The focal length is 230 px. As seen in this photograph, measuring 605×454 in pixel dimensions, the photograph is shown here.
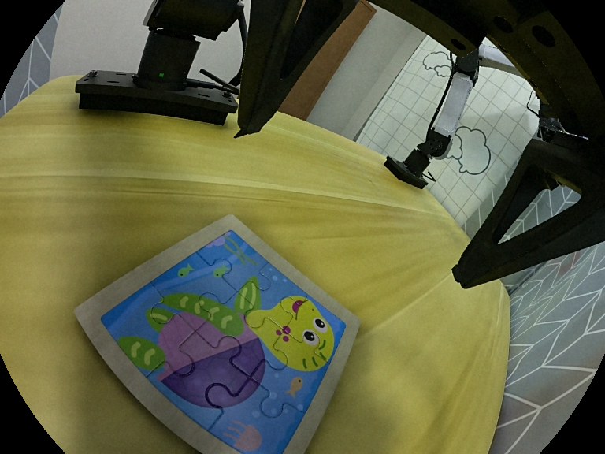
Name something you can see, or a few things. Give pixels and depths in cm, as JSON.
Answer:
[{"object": "sea turtle puzzle board", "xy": [186, 429], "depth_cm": 4.9}]

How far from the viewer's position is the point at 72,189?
86 mm

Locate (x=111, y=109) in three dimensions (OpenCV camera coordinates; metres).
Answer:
(-0.202, -0.124, 0.154)

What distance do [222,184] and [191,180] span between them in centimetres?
2.5

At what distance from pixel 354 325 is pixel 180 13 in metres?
0.283

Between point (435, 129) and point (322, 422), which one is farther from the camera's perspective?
point (435, 129)

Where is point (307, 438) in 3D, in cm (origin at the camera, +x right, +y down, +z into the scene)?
(0.2, 8.8, 6.5)

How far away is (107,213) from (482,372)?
354 mm

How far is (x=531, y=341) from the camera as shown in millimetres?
185

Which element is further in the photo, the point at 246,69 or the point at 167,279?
the point at 167,279

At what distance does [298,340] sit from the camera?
10.1cm

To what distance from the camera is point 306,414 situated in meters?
0.074

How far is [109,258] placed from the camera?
0.081 metres

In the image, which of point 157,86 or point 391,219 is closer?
point 157,86

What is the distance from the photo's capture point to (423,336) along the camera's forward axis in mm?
154

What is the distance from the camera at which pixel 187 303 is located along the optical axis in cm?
8.6

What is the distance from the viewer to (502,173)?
493 mm

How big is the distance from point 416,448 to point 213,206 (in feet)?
0.680
